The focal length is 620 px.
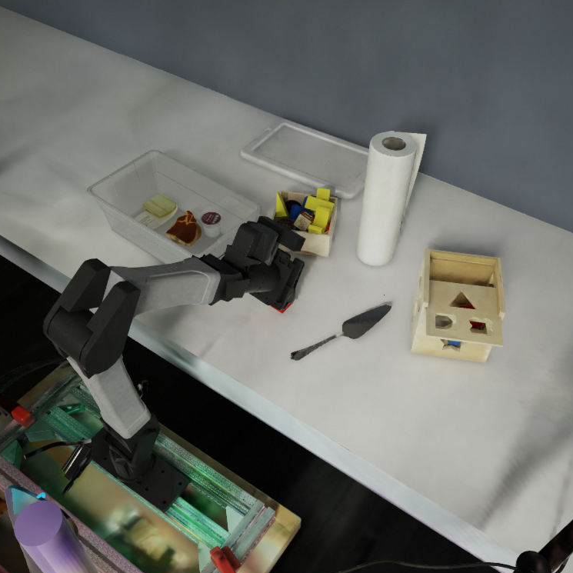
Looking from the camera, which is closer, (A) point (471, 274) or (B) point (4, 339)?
(A) point (471, 274)

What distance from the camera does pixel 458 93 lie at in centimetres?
137.4

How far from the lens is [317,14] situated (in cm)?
146.3

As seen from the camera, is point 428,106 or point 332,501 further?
point 332,501

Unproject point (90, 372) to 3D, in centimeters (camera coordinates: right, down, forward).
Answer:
(-25.3, 11.1, 80.1)

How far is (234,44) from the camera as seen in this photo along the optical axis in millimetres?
1671

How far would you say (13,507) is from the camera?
2.723 ft

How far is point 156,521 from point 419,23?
1123 mm

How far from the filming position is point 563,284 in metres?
1.304

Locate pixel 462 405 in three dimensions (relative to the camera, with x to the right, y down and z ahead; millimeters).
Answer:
(312, 211, 1101)

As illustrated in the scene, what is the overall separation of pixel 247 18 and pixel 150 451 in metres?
1.117

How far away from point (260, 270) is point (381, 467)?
385 millimetres

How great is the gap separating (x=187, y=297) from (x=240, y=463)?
137.7cm

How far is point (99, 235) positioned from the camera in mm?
1396

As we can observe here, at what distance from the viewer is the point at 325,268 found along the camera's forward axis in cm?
133.1

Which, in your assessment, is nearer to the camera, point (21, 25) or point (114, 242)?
point (114, 242)

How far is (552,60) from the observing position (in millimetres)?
1213
